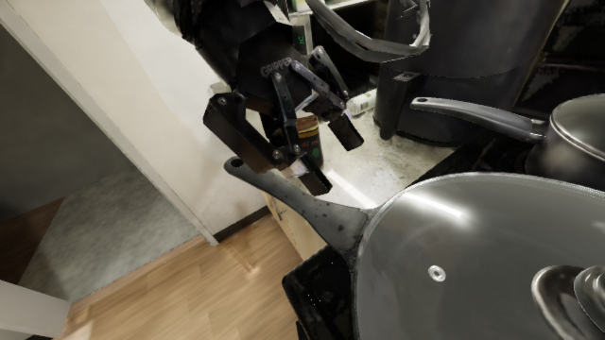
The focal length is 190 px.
Tell me if the pan at pixel [347, 234] is beyond 10 cm from the camera.
Yes.
For this image, determine the depth of the point at [594, 155]. Tell me briefly.
I'd estimate 18.3 cm.
Say the depth of the point at [303, 311]. Tell me briefly.
The camera is 20.3 cm from the point at [303, 311].
Less than 50 cm from the camera: is that where the point at [208, 88] is?
No.
Between the saucepan at pixel [561, 154] and the pan at pixel [347, 234], what's the distance? Tell me briefly.
Looks like 25.3 cm.
What is the range offset of the point at [122, 311] behind the point at [80, 80]? Tell me briefly.
The point at [122, 311] is farther by 46.9 cm.
